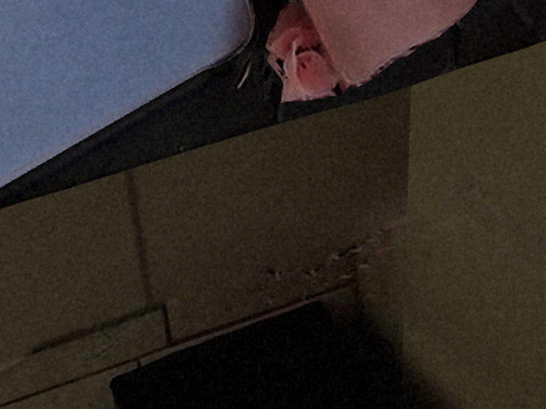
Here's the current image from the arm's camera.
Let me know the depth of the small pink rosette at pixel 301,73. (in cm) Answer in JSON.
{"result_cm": 34.1}
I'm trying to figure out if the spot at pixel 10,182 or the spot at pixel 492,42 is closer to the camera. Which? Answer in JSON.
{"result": "spot at pixel 10,182"}
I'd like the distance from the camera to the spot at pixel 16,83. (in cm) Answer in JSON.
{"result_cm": 31.6}
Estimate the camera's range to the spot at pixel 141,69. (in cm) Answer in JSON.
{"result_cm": 33.4}
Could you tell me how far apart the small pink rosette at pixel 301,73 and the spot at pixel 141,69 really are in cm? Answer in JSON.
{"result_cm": 5.3}
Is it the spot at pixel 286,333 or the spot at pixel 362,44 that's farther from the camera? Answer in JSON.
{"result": "spot at pixel 286,333"}
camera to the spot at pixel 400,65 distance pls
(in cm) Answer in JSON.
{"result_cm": 40.0}
